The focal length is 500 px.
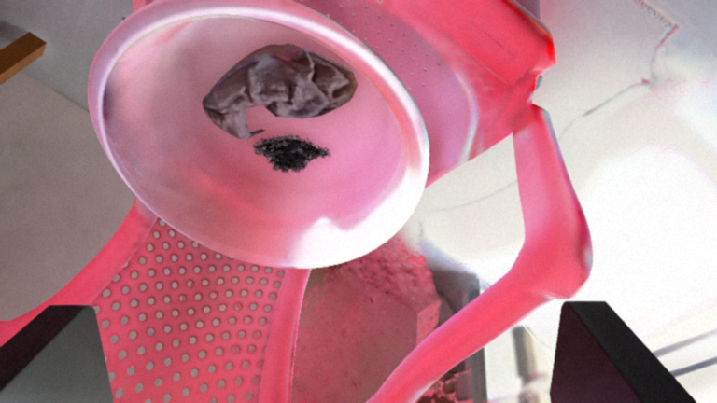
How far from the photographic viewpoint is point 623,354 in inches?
2.72

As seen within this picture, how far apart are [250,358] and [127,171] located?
25.1 cm

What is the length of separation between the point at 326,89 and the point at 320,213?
16.8 cm

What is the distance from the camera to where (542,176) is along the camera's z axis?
0.457m

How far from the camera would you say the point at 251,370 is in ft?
1.871

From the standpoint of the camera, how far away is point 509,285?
0.436m

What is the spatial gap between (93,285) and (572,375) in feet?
1.798

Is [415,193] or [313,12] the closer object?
[313,12]

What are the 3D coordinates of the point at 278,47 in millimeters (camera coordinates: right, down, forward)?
(-83, -160, 516)

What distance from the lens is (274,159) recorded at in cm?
59.6

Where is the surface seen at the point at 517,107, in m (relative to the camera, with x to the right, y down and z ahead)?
(0.166, -0.098, 0.519)

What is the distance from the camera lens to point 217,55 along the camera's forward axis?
1.785 feet

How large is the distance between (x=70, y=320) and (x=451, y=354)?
0.473m

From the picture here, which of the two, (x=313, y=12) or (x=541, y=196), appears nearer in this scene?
(x=313, y=12)

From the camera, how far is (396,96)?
429mm

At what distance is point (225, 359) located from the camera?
1.870 feet

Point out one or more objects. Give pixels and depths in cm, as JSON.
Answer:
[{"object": "brown rag", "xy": [294, 82], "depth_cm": 52.0}]

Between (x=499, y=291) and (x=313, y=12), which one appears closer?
(x=313, y=12)
